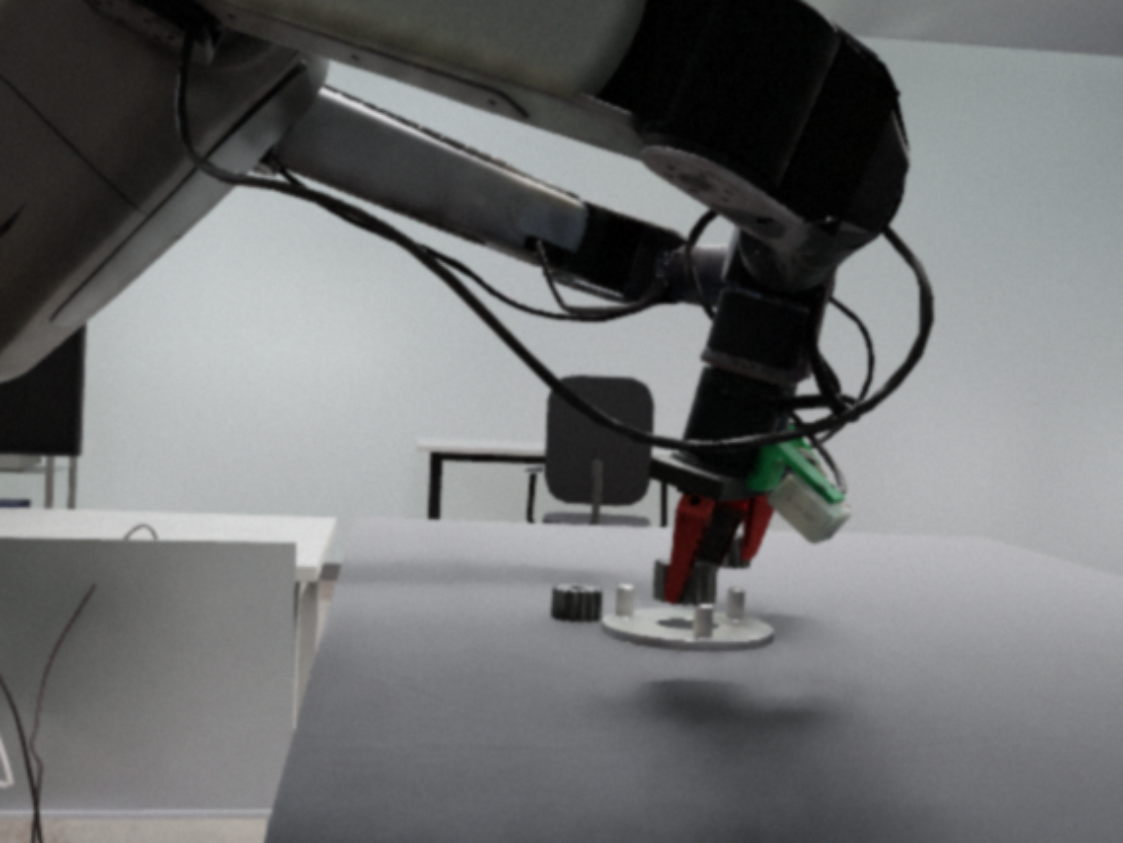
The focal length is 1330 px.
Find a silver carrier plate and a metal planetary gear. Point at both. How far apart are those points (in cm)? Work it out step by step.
Silver carrier plate: at (723, 632), depth ≈ 103.5 cm
Metal planetary gear: at (703, 587), depth ≈ 87.7 cm
Difference in the image plane ≈ 6.6 cm
Depth difference = 103.5 - 87.7 = 15.8 cm
Straight-line distance = sqrt(difference in the image plane^2 + depth difference^2) = sqrt(6.6^2 + 15.8^2) = 17.1 cm
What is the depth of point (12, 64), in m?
0.826
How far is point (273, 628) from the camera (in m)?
2.021
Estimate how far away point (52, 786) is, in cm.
199.1
